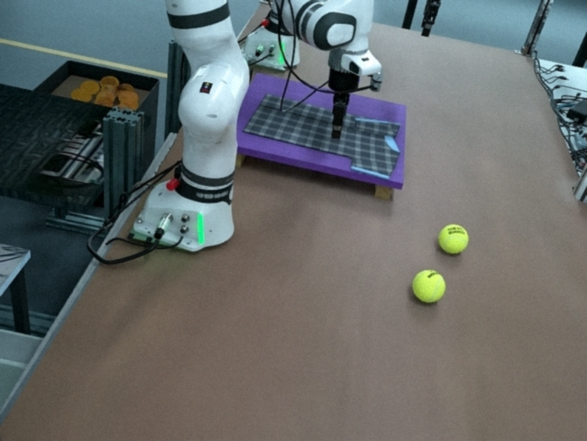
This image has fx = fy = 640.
the point at <59, 104> observed depth: 2.23 m.
the point at <44, 220> observed depth: 2.59 m.
the point at <578, 280> observed depth: 1.55 m.
the point at <295, 65> observed depth: 2.33 m.
the point at <462, 243> observed depth: 1.51 m.
the point at <189, 80> observed depth: 1.20 m.
the point at <69, 79> range from camera: 2.82 m.
